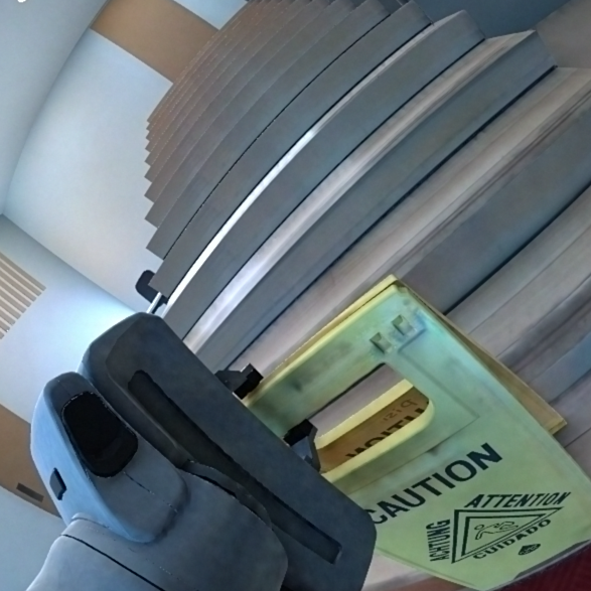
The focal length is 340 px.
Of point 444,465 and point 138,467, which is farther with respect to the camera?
point 444,465

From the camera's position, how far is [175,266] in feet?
5.477

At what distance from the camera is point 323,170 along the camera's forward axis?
1.167 m

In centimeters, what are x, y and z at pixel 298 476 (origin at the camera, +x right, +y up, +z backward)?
(0.0, -10.0, -16.8)

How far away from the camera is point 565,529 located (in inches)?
10.94

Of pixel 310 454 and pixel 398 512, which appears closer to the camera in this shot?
pixel 310 454

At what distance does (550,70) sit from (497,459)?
1.181 metres

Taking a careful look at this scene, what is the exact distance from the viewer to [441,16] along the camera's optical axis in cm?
103.7

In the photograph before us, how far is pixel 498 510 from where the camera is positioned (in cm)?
25.4

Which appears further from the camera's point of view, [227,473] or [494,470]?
[494,470]

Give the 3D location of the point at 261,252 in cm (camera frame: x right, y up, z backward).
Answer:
(-13.2, 16.7, -128.3)

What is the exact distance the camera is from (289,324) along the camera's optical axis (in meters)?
1.056

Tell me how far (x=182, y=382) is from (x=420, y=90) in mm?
1275

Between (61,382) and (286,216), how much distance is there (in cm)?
122.6

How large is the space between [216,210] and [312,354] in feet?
4.778

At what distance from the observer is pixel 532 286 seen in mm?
598

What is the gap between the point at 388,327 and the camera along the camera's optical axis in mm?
182
